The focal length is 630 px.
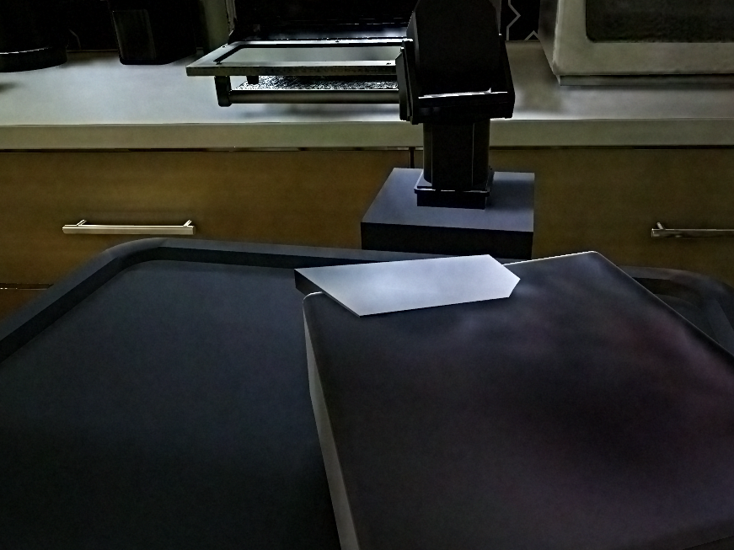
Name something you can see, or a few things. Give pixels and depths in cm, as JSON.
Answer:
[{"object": "coffee grinder", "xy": [144, 5], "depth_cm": 119.7}]

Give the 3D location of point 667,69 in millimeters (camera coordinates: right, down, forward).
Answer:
(425, -291, 877)

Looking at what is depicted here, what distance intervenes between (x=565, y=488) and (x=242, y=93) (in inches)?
30.89

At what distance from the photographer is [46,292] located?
0.323 meters

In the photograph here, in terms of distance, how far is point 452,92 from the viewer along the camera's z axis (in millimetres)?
529

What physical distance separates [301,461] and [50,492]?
0.266ft

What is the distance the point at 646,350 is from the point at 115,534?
165 mm

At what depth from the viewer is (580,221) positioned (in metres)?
0.832

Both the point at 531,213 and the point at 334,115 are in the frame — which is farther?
the point at 334,115

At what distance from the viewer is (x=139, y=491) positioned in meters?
0.207

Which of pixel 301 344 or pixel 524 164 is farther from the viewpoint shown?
pixel 524 164

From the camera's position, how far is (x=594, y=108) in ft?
2.666

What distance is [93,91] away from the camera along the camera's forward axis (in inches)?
41.28

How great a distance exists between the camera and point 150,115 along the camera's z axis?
2.883 feet

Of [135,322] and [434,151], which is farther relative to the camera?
[434,151]

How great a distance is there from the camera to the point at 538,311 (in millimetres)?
200

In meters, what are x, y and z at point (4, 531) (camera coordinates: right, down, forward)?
(-0.110, 0.078, 0.195)

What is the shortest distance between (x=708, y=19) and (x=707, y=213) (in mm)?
267
